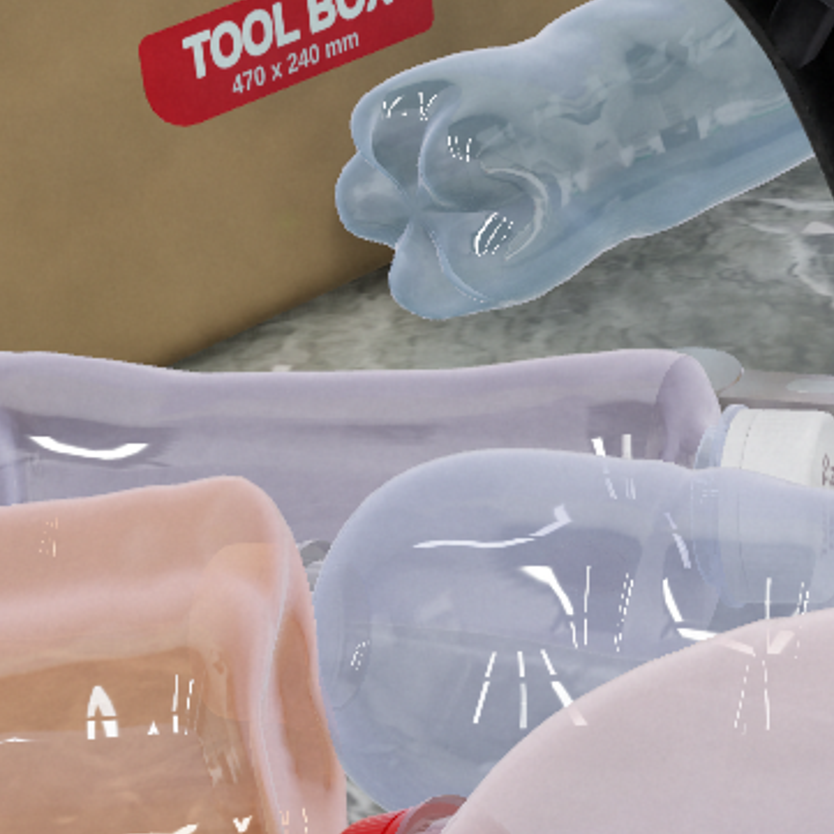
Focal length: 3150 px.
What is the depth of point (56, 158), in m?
0.676
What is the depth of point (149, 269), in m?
0.704
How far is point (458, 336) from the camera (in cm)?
72.1
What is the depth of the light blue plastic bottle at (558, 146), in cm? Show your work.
Physical size ≈ 5.2 cm
Edges: (508, 46), (610, 249)
Size in pixels = √((610 − 508)² + (249 − 46)²) = 227 px
Distance from the camera = focal length × physical size ÷ size in pixels = 3150 × 5.2 ÷ 227 = 72.2 cm
